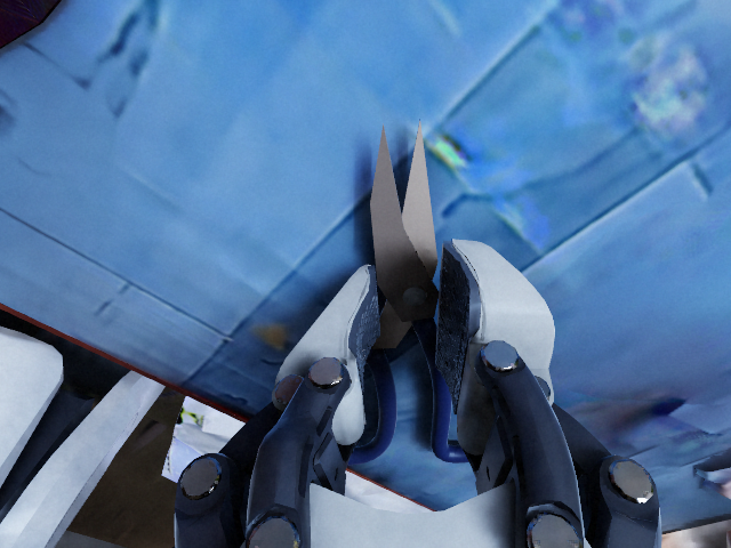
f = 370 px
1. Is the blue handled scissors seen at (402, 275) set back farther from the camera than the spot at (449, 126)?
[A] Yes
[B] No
[A] Yes
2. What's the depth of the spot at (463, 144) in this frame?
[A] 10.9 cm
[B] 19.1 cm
[A] 10.9 cm
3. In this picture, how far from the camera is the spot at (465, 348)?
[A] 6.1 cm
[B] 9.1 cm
[B] 9.1 cm
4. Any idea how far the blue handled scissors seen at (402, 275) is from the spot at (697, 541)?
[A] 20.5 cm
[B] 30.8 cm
[B] 30.8 cm
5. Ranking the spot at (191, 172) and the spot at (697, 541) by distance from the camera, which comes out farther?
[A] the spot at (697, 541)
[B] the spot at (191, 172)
[A] the spot at (697, 541)
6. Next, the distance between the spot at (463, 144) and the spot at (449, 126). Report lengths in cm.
0.7 cm
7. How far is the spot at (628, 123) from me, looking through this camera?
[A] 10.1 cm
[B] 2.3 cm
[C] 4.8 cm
[A] 10.1 cm
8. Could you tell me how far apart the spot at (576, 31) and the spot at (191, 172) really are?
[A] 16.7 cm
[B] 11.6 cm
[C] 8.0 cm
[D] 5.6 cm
[B] 11.6 cm
